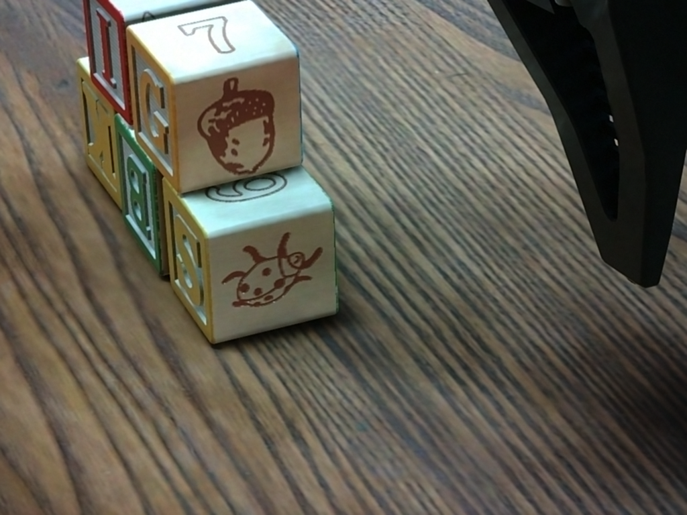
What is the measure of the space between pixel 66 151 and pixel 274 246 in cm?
10.9

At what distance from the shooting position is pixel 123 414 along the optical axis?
1.808ft

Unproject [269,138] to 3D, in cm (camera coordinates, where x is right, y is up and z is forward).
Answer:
(-1.6, 2.6, 57.3)

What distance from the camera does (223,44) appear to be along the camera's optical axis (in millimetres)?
567

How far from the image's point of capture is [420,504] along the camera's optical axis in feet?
1.70

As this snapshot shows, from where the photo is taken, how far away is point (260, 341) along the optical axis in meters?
0.57

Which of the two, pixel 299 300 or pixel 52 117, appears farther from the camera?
pixel 52 117

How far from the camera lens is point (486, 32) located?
707mm

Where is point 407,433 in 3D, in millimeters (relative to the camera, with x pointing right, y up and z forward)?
(13, -37, 541)

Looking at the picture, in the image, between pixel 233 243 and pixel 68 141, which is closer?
pixel 233 243

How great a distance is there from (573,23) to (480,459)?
3.69 inches

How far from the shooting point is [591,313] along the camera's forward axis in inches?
22.83

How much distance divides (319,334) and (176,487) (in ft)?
0.21

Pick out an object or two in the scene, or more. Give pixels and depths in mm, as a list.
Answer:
- acorn alphabet block [213, 71]: 559 mm
- ladybug alphabet block [235, 255]: 563 mm

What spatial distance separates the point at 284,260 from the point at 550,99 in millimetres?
88

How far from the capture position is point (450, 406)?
0.55 metres

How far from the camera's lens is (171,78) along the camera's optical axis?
55.6cm

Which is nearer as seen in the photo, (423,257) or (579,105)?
(579,105)
